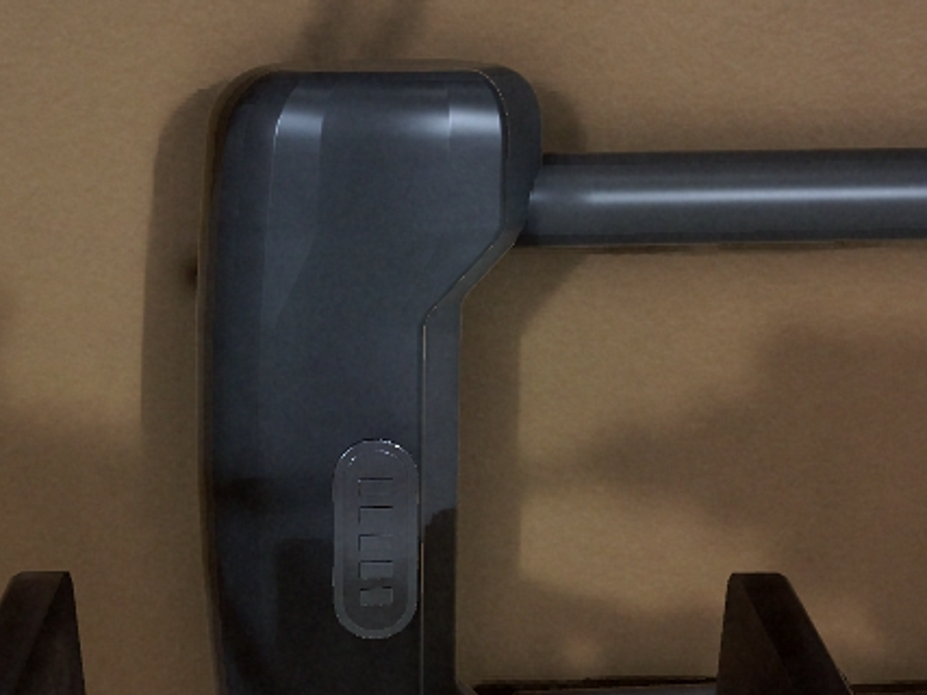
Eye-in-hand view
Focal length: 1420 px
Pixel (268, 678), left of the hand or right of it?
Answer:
Left, that's it.
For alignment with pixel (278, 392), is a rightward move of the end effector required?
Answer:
No
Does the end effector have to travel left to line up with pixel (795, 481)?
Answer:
No
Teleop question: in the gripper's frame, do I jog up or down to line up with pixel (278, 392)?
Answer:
It's up in the gripper's frame.
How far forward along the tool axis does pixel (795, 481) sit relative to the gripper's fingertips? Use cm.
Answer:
Approximately 7.4 cm.
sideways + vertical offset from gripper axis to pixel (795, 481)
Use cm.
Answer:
Move 7.3 cm right and 1.3 cm down.
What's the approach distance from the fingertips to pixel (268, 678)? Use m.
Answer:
Estimated 0.039 m.
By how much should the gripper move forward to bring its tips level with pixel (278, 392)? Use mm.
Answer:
40 mm or so.
